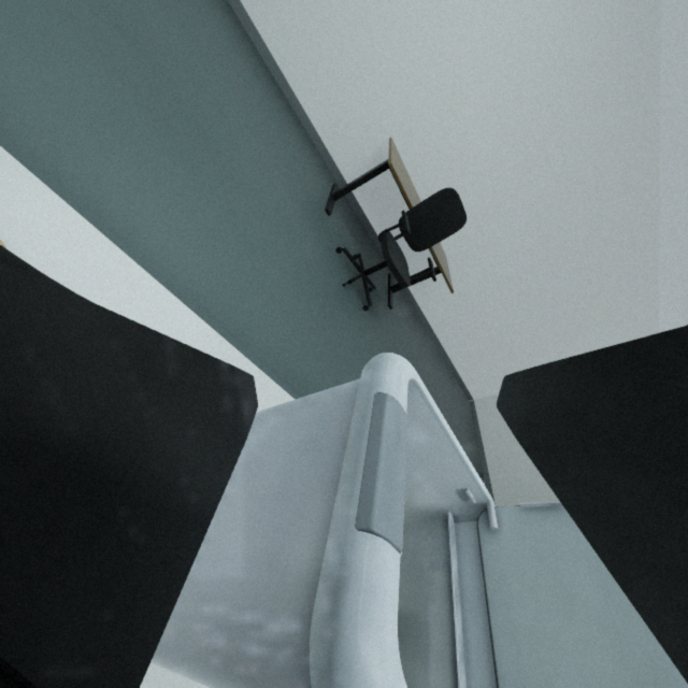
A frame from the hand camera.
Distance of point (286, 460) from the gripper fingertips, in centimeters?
about 13.3 centimeters
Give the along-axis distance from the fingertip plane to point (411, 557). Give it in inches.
about 4.1 inches
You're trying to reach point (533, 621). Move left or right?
right
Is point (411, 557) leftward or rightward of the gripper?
right
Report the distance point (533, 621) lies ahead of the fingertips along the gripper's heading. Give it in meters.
about 0.033 meters
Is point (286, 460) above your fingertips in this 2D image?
no
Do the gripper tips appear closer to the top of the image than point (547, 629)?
yes
